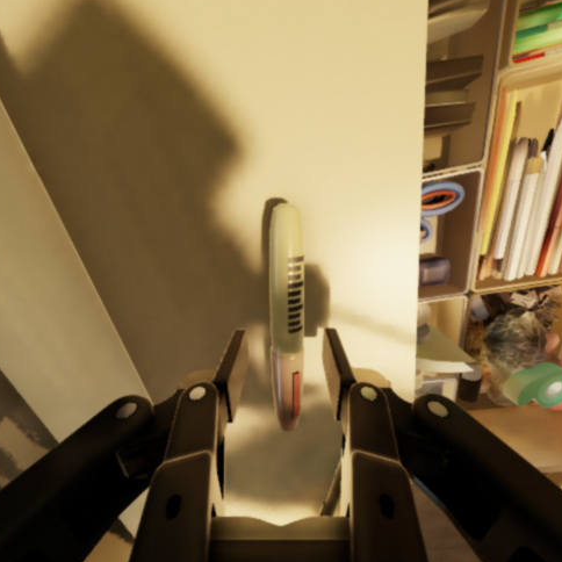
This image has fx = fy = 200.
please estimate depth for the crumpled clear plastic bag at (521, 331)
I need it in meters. 0.250 m.
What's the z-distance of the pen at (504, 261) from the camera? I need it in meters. 0.257 m.
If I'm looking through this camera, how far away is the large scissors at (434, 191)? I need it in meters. 0.244 m.
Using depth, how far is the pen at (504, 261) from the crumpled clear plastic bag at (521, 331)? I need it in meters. 0.092 m.
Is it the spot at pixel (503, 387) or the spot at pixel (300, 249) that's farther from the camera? The spot at pixel (503, 387).
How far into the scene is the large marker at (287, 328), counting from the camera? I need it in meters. 0.105 m.
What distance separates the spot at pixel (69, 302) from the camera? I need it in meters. 0.087 m.
